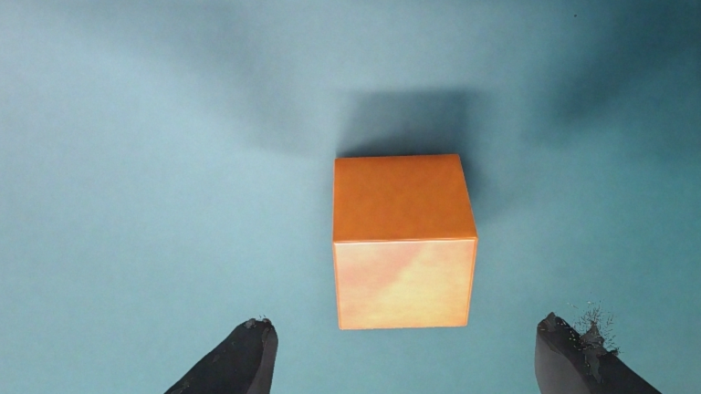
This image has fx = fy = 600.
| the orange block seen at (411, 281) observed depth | 11cm |
